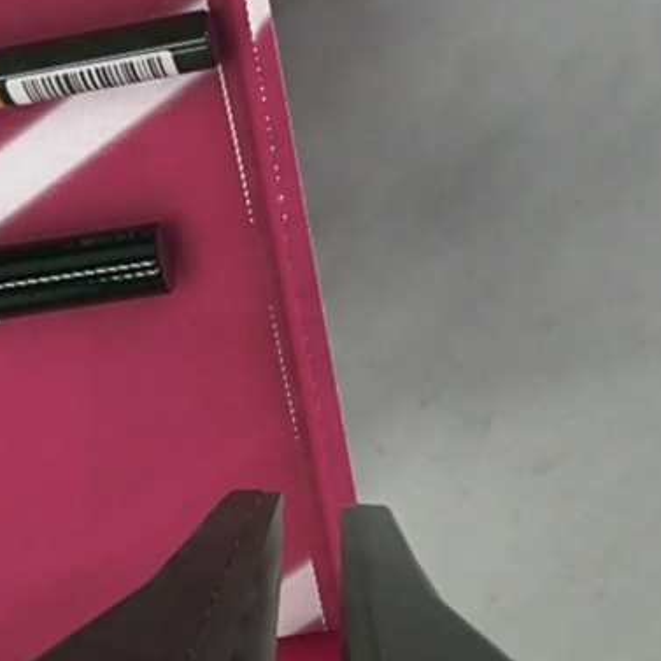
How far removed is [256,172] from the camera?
23.8 cm

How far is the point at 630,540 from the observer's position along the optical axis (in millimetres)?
391

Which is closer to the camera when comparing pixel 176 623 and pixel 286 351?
pixel 176 623

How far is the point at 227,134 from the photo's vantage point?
0.24 metres

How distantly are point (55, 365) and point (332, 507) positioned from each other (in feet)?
0.21

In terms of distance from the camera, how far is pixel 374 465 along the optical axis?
39.1cm

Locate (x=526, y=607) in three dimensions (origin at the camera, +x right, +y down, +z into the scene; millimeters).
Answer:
(62, 87, 399)

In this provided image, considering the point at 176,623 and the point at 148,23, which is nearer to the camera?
the point at 176,623

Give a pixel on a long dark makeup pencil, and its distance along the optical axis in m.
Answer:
(14, 72), 0.228 m

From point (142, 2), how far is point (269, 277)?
0.06m

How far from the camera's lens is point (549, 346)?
379 mm

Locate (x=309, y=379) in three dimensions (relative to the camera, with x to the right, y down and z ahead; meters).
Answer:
(-0.004, 0.008, 0.219)

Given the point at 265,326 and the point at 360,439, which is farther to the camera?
the point at 360,439

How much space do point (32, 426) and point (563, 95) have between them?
18.6 cm

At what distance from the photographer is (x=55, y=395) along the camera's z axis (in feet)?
0.83

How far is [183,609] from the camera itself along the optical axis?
10.2cm

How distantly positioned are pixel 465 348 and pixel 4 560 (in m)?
0.16

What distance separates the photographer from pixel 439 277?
0.38 metres
